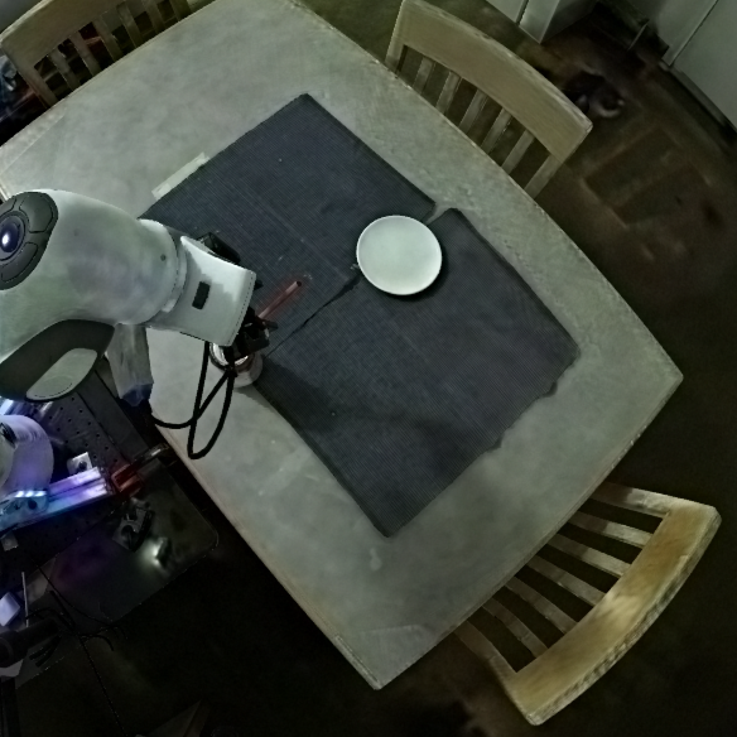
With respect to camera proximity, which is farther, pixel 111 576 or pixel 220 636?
pixel 220 636

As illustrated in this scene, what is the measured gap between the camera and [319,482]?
2.658 feet

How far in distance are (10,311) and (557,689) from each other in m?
0.79

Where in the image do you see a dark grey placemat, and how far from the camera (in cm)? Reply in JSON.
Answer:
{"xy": [412, 380], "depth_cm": 85.3}

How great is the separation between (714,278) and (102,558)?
214.4 centimetres

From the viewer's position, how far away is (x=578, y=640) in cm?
73.2

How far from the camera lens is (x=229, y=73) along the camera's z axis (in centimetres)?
93.7

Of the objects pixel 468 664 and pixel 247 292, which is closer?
pixel 247 292

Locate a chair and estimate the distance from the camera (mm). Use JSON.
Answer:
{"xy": [653, 582], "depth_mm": 727}

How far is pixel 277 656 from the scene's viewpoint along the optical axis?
4.696 ft

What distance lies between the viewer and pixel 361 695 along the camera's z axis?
1435 mm

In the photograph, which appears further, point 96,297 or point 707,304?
point 707,304

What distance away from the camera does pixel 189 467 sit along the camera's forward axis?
0.79 meters

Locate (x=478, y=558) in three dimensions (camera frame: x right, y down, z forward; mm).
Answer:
(177, 289, 814)

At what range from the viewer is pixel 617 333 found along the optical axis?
0.91m

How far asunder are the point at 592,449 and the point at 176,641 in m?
1.24

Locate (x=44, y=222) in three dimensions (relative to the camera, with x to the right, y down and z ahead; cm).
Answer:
(-19.4, -8.9, 28.7)

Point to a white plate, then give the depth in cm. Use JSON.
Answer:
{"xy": [413, 255], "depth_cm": 88.9}

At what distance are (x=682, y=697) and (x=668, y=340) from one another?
1.25m

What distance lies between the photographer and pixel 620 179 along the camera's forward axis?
6.140ft
